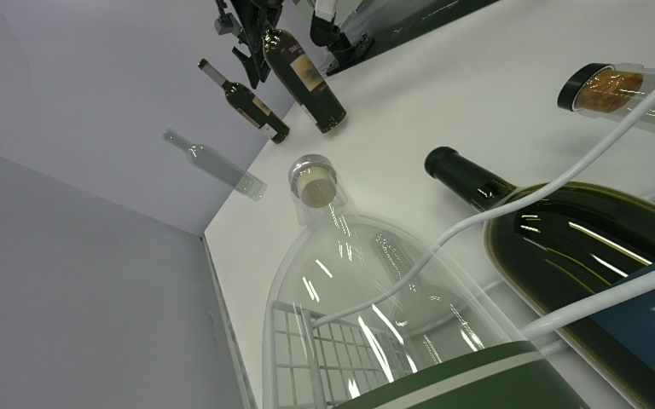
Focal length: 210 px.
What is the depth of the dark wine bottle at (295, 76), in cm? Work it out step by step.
Real size ~ 7.3 cm
Opposite edges: (284, 85), (313, 64)
Size in pixels = sqrt((313 - 284)**2 + (85 - 64)**2) = 36 px
Depth = focal length * real size / size in pixels = 210 * 7.3 / 36 = 42.6 cm
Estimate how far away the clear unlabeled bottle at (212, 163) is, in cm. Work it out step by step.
Real size ~ 5.8 cm
Opposite edges: (207, 172), (220, 152)
Size in pixels = sqrt((220 - 207)**2 + (172 - 152)**2) = 24 px
Depth = focal length * real size / size in pixels = 210 * 5.8 / 24 = 50.8 cm
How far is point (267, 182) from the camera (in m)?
0.618
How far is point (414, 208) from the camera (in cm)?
25.7
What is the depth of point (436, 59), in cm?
38.3
